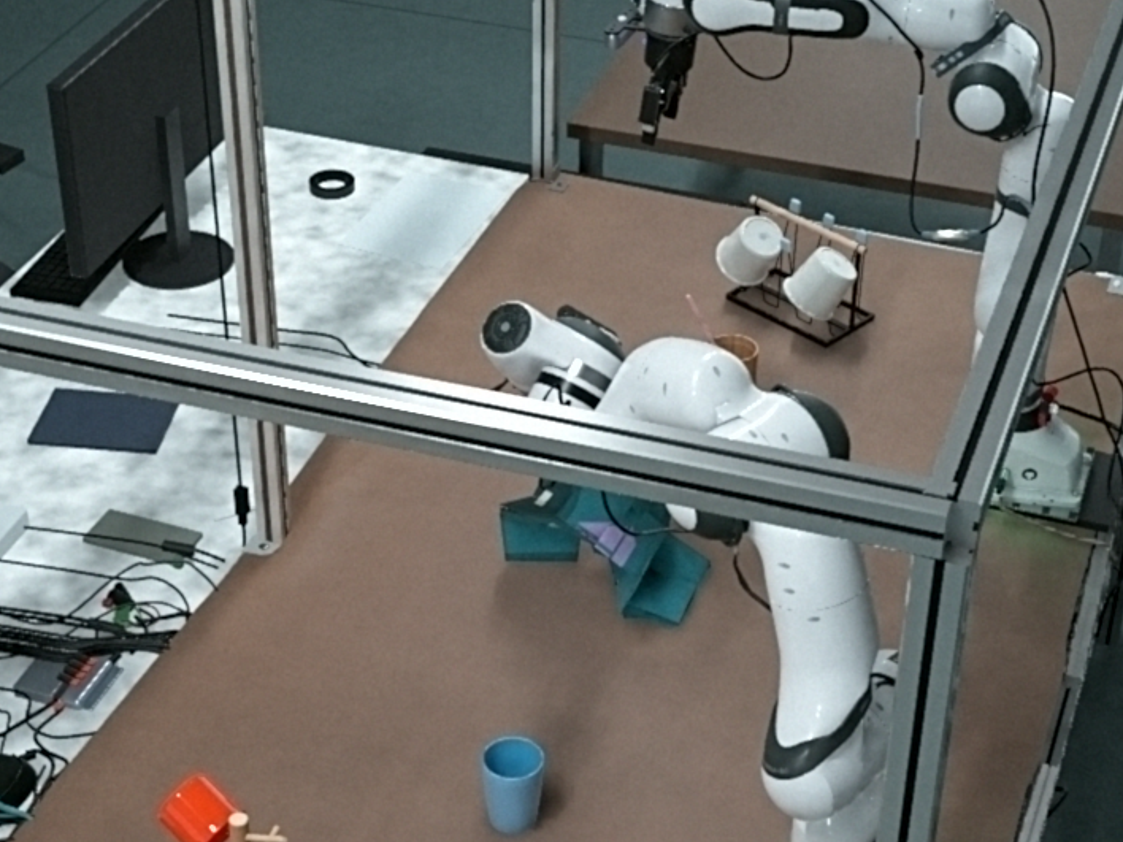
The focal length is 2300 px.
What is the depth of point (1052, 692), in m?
3.168
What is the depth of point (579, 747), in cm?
306.4
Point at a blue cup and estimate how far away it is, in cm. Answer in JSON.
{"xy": [505, 768], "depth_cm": 294.8}
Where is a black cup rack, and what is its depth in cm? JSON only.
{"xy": [749, 306], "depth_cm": 396.9}
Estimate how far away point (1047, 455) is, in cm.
346.7
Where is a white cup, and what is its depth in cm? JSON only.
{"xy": [835, 273], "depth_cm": 378.3}
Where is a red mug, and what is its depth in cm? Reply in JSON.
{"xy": [197, 811], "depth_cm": 252.7}
